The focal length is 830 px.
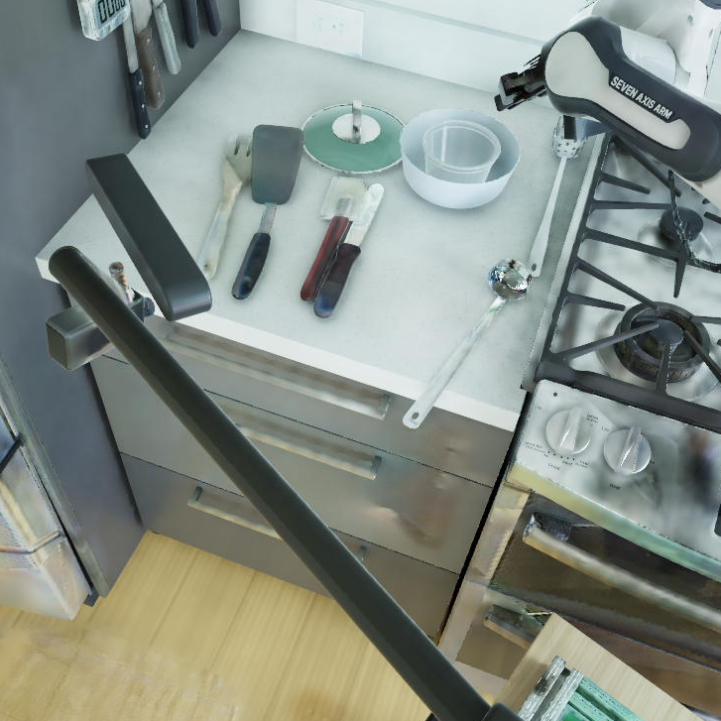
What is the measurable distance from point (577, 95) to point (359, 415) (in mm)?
516

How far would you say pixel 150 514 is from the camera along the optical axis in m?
1.70

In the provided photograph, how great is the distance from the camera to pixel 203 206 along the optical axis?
119.6 centimetres

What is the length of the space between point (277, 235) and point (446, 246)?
0.24 meters

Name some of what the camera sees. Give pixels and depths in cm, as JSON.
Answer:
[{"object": "pasta server", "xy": [540, 252], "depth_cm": 116.8}, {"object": "wooden fork", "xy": [206, 263], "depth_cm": 111.3}, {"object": "glass lid", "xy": [338, 127], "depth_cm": 128.5}, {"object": "spatula", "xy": [270, 173], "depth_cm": 121.0}]

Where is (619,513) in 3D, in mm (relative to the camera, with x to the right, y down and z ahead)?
(294, 173, 939)

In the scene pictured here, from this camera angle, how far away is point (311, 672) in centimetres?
167.9

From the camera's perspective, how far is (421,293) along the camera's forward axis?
1.12m

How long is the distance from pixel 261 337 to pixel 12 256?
0.34 metres

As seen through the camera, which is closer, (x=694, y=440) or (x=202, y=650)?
(x=694, y=440)

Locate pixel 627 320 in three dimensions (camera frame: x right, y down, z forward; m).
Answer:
(0.352, -0.052, 1.094)

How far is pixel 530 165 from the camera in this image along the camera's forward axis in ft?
4.26

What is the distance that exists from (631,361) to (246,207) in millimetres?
577

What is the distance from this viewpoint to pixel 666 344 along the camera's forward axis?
102.7cm

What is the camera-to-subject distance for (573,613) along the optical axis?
1256 mm

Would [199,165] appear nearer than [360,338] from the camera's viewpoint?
No

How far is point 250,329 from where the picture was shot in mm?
1066

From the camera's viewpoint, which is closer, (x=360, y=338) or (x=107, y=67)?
(x=360, y=338)
